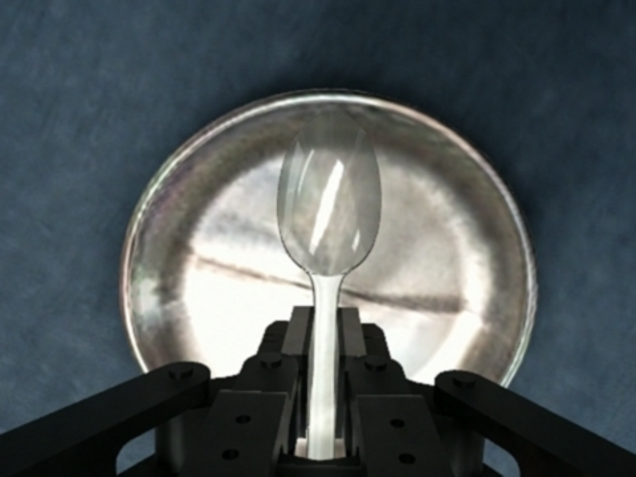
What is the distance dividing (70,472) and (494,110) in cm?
14.9

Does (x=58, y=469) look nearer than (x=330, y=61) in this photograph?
Yes

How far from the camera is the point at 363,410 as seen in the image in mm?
85

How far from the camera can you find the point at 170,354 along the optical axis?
184 millimetres

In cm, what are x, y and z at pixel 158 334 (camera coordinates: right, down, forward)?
(-5.6, 3.4, 18.1)

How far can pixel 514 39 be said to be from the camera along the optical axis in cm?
15.7

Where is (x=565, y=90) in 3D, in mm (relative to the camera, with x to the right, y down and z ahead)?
(80, -48, 160)

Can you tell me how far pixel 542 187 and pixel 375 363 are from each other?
0.098 m

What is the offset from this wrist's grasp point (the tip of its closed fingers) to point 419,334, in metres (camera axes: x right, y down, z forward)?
(0.035, 0.003, 0.034)

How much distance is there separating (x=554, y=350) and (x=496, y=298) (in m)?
0.035

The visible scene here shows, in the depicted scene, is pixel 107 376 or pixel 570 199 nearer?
pixel 570 199

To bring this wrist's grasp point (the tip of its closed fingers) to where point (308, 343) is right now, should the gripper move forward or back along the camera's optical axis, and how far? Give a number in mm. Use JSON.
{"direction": "back", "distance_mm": 25}

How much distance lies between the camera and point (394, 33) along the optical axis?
158 mm

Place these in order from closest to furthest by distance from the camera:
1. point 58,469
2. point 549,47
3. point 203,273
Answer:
1. point 58,469
2. point 549,47
3. point 203,273

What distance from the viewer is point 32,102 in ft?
0.550

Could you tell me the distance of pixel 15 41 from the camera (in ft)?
0.534

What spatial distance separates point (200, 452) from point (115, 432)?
0.024 meters

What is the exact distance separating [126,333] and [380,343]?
0.090 m

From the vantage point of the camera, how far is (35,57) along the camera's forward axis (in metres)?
0.164

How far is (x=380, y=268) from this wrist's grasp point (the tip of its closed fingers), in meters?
0.041

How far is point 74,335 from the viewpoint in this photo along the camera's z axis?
19.1 cm

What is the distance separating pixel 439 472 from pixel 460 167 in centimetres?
11.0

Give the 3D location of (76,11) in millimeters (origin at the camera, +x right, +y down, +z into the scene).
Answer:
(-75, -70, 160)

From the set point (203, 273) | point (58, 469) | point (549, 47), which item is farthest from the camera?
point (203, 273)

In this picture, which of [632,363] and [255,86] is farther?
[632,363]

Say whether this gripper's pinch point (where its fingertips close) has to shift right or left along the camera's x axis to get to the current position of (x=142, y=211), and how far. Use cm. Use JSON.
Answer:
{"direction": "left", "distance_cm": 5.7}

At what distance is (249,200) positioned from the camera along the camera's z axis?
0.568 feet
